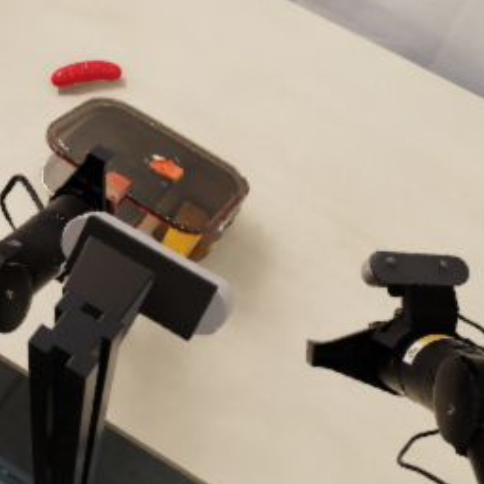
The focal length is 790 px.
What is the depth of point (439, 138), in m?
1.111
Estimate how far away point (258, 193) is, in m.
1.014
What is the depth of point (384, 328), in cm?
66.0
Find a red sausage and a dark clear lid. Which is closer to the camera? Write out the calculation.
Red sausage: pixel (97, 70), depth ≈ 105.7 cm
Dark clear lid: pixel (197, 208), depth ≈ 85.4 cm
Compare the depths: 85.4 < 105.7
Answer: dark clear lid
